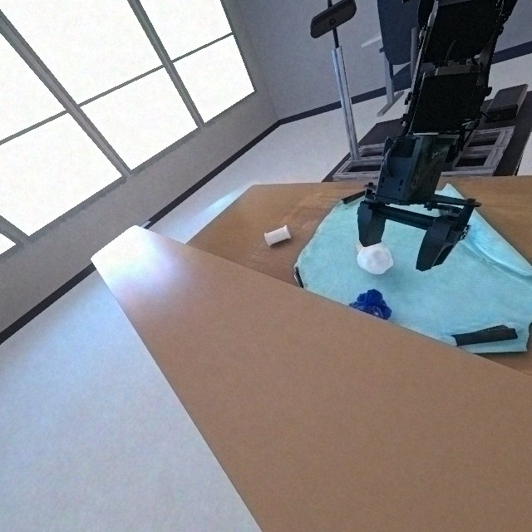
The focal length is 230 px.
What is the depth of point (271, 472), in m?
0.120
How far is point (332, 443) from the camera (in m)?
0.118
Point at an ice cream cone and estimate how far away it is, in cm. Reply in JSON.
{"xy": [367, 261], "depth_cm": 30.6}
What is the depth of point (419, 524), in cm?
8.9
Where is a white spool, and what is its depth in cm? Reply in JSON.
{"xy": [282, 235], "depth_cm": 47.2}
